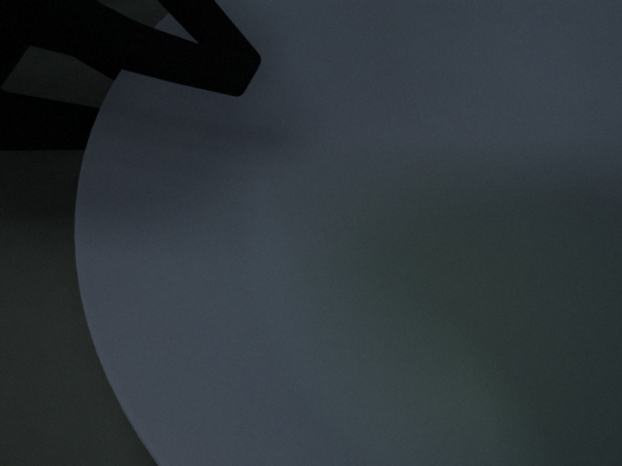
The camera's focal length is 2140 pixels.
<question>What is the Euclidean distance between pixel (297, 174) and pixel (178, 247), in inches?</question>
<answer>1.8 in</answer>
<question>How far back from the lens is pixel (168, 152), in inches?</question>
<answer>22.1 in</answer>
<question>how far away is pixel (191, 64) from the camera in this shot
Use inches.</question>
<answer>21.4 in</answer>
<question>How far away does pixel (423, 89) sit from the point where this was shot, in inches?</question>
<answer>23.5 in</answer>
